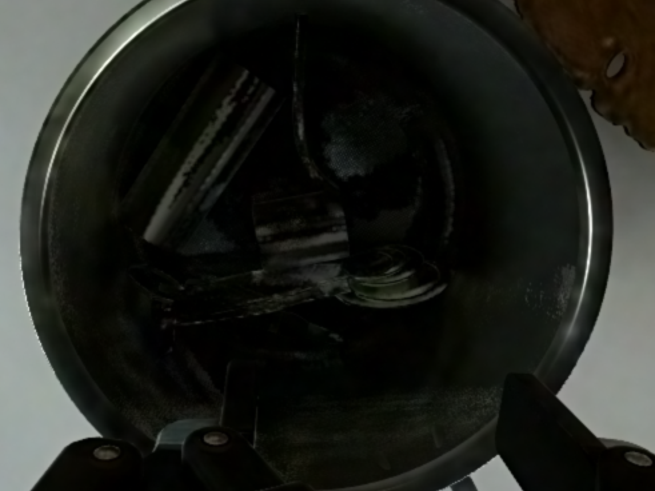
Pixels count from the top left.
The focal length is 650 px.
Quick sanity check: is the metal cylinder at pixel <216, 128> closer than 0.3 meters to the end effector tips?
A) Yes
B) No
A)
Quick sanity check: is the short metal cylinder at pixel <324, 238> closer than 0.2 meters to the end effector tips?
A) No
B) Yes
B)
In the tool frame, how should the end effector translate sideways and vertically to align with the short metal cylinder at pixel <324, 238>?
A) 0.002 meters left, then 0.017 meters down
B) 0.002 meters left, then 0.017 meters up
B)
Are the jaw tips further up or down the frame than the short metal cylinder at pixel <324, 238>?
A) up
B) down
B)
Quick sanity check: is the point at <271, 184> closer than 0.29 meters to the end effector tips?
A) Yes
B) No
A)
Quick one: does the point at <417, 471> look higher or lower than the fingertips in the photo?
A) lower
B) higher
A)
